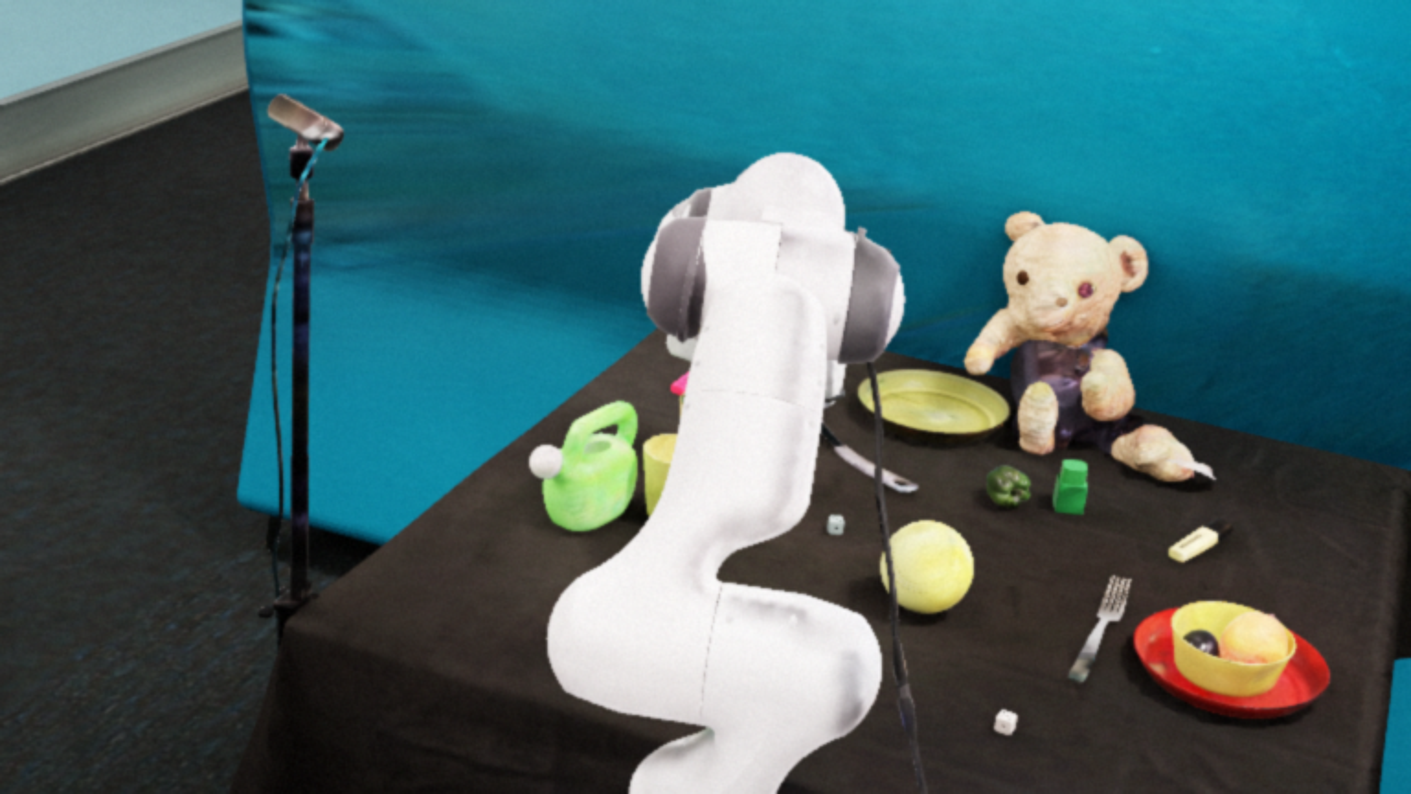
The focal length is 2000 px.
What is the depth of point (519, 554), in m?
2.070
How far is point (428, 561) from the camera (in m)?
2.039
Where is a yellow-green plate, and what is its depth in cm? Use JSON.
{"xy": [943, 401], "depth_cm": 252.4}
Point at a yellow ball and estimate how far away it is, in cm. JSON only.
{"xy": [919, 559], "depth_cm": 198.0}
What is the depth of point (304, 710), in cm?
194.9
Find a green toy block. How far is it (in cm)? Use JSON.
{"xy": [1075, 487], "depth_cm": 225.5}
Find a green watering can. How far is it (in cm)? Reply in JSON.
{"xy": [585, 462], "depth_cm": 209.9}
